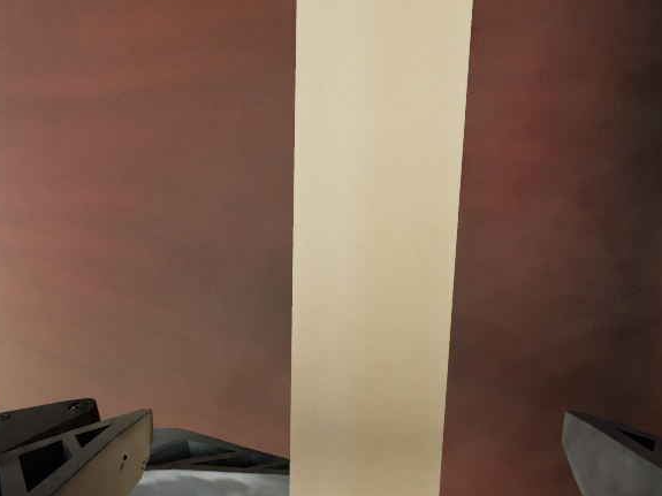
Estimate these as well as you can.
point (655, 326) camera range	24.7 cm
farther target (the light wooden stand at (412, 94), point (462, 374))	point (462, 374)
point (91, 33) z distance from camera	43.3 cm
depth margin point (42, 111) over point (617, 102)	24.0 cm
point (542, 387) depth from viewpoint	27.8 cm
